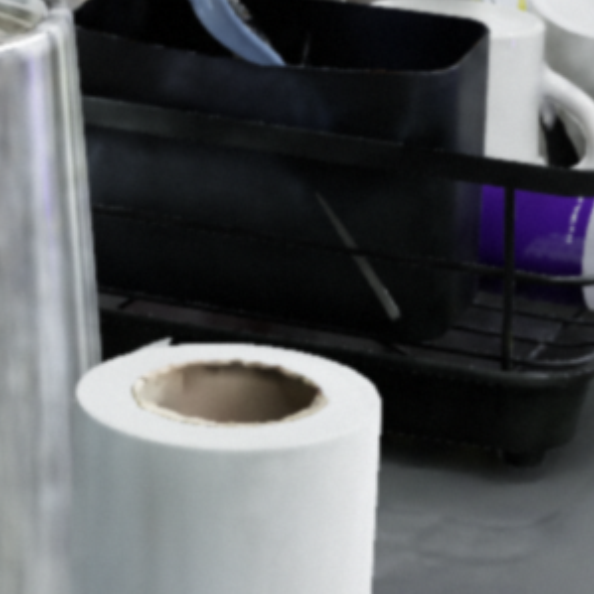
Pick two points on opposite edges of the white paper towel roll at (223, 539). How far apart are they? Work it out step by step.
True size ≈ 6.3 cm
Edge pixels: (71, 536), (373, 543)
Apparent size = √((373 - 71)² + (543 - 536)²) = 302 px
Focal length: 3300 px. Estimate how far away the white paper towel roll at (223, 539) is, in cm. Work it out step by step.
Distance = focal length × true size / apparent size = 3300 × 6.3 / 302 = 68.8 cm
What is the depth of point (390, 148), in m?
1.17
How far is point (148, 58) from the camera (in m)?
1.20
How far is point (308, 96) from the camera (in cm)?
117.4
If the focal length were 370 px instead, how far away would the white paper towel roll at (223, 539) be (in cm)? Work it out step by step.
Distance = focal length × true size / apparent size = 370 × 6.3 / 302 = 7.7 cm
